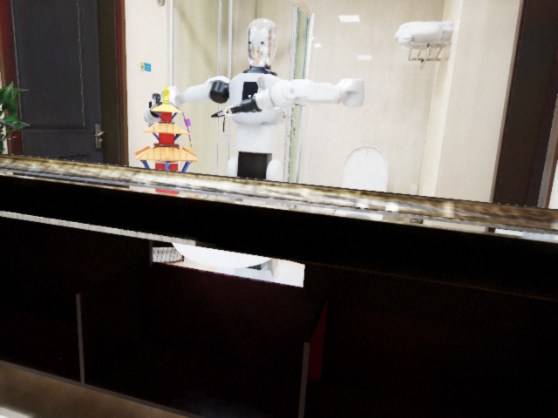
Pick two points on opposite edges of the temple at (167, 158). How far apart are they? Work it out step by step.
Real size ≈ 24.2 cm
Opposite edges: (136, 155), (196, 161)
Size in pixels = √((196 - 136)² + (161 - 155)²) = 60 px
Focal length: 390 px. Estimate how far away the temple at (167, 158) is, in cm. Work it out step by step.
Distance from the camera = focal length × real size / size in pixels = 390 × 24.2 / 60 = 157.3 cm
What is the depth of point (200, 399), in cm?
131.0
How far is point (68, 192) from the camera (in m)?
1.23
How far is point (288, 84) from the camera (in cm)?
142.4
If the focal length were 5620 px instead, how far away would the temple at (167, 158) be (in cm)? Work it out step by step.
Distance from the camera = focal length × real size / size in pixels = 5620 × 24.2 / 60 = 2266.7 cm
